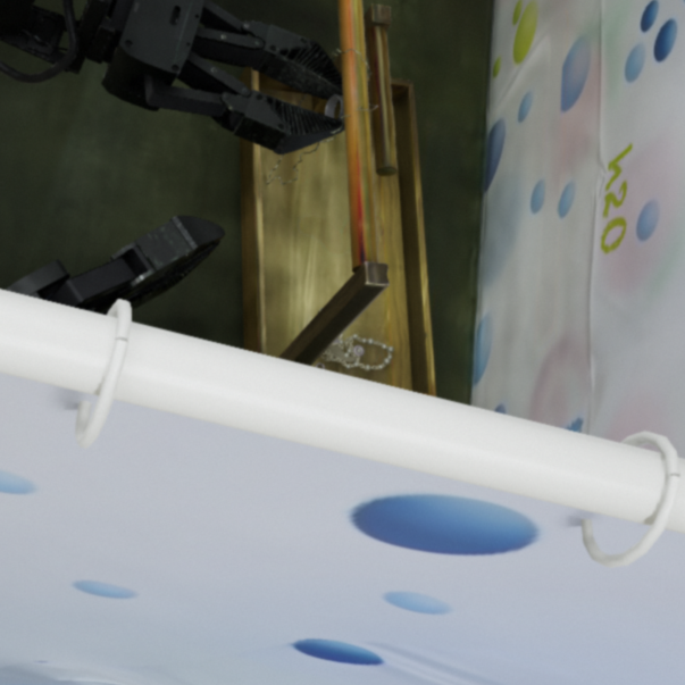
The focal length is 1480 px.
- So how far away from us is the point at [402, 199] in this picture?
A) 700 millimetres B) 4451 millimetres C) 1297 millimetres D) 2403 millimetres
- C
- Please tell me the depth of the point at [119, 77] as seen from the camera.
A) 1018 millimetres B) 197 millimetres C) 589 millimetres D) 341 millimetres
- A
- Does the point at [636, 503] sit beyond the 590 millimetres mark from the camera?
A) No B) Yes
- A
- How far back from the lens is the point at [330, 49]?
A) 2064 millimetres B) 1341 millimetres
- B
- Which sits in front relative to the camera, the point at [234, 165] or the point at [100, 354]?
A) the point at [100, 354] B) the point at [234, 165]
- A
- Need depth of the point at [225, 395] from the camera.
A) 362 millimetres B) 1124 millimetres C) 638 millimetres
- A
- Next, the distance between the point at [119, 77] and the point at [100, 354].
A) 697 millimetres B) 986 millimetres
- A
